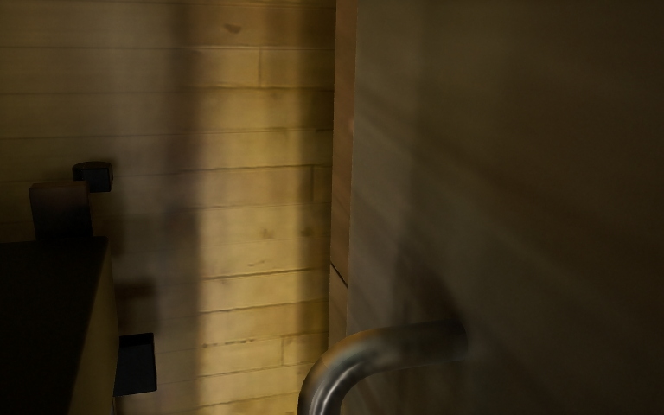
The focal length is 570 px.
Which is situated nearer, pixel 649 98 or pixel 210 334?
pixel 649 98

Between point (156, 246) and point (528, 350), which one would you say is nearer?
point (528, 350)

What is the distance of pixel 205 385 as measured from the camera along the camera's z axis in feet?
3.030

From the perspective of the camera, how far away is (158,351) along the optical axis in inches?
34.75

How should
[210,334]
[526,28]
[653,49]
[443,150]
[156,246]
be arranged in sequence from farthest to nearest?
[210,334], [156,246], [443,150], [526,28], [653,49]

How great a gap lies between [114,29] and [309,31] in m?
0.258

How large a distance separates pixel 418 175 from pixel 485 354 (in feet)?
0.132

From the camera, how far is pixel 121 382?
0.784 meters

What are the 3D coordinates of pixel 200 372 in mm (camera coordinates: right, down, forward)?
(-212, 265, 914)

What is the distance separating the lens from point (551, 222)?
8.0 centimetres

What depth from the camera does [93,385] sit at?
19.95 inches

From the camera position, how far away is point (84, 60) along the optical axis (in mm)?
729

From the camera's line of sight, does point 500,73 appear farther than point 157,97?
No

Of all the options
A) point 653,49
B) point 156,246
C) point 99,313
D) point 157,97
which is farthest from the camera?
point 156,246

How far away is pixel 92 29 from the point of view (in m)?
0.721

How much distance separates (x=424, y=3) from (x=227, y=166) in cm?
72.9

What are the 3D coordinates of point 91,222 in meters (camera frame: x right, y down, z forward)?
(-0.303, 0.019, 0.713)

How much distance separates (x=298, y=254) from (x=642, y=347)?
839 millimetres

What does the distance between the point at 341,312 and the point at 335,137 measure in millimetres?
233

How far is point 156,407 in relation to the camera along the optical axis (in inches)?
35.90

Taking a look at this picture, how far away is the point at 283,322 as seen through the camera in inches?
36.52

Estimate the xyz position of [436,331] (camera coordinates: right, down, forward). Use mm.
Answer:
(19, 23, 105)

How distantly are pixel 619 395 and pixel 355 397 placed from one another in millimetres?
118
